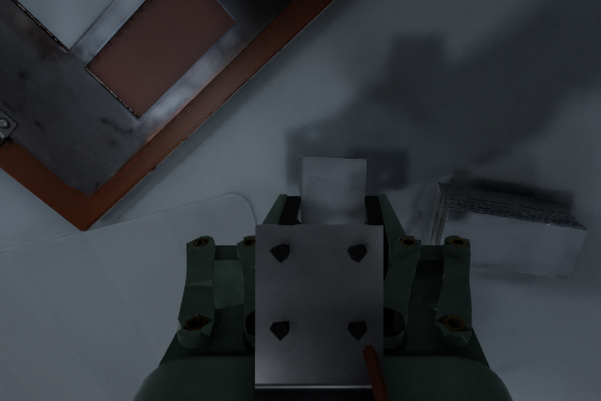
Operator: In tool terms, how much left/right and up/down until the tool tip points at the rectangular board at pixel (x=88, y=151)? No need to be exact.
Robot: left: 5 inches, up: 1 inch
